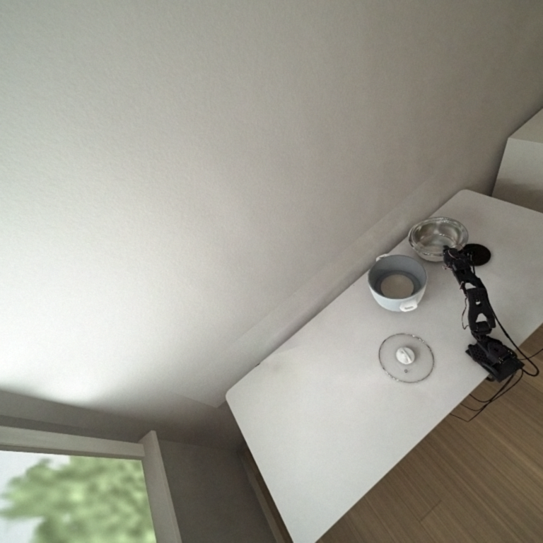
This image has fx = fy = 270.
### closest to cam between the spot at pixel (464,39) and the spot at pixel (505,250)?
spot at pixel (464,39)

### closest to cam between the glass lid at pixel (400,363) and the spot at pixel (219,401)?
glass lid at pixel (400,363)

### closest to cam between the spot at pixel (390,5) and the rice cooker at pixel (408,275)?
spot at pixel (390,5)

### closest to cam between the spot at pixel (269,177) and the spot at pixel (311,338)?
spot at pixel (269,177)

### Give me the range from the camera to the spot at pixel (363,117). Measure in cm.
81.9

